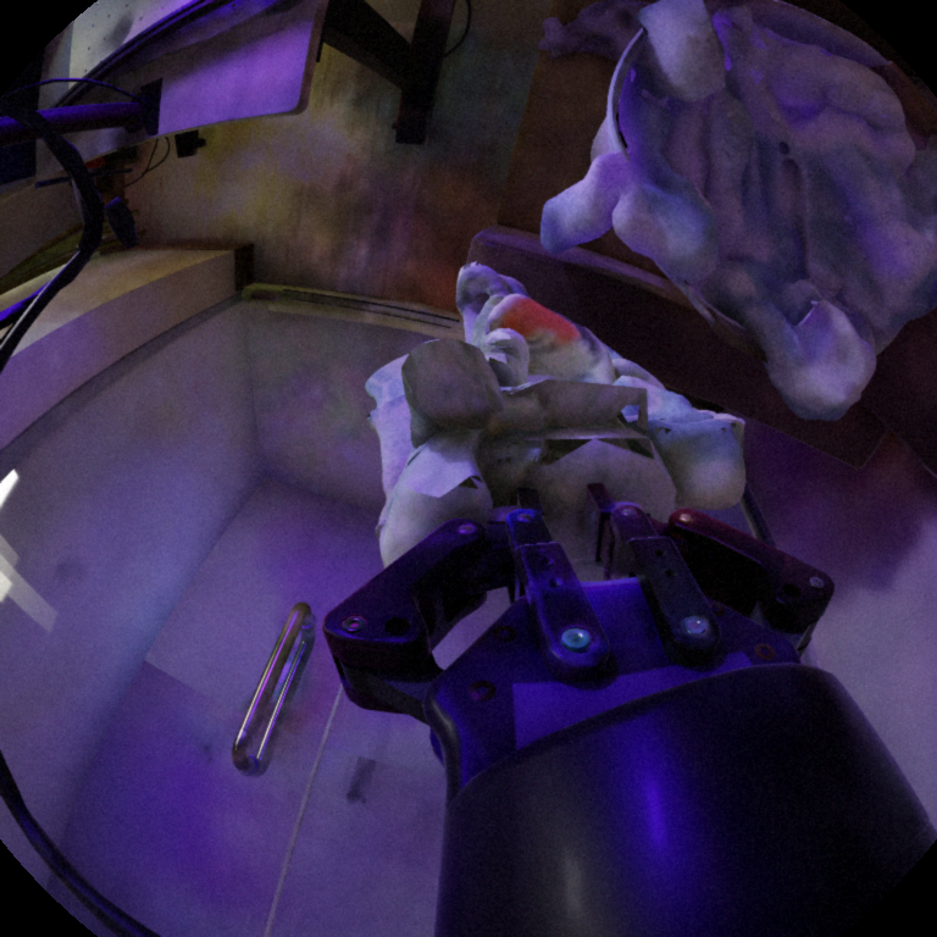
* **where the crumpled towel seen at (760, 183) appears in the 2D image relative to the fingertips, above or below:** above
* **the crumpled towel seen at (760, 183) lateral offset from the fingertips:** right 25.3cm
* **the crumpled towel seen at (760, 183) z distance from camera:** 26.8cm
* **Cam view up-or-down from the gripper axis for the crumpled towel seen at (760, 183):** up
